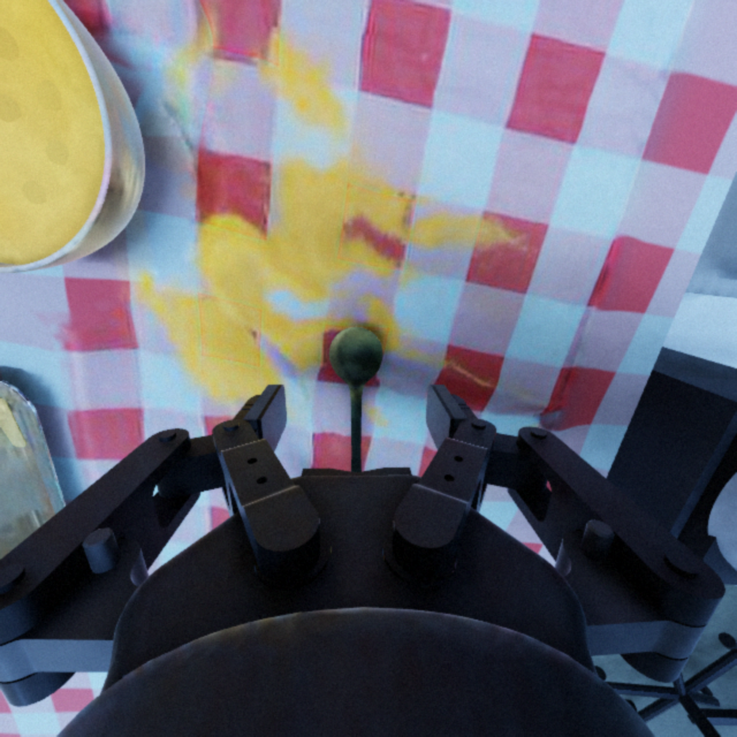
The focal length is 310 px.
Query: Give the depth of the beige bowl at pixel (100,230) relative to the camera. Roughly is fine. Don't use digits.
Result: fourteen centimetres
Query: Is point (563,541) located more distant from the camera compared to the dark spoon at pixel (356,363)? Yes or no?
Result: no
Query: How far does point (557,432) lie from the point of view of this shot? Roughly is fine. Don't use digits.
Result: twenty-three centimetres
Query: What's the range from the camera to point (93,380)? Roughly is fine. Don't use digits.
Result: twenty-one centimetres
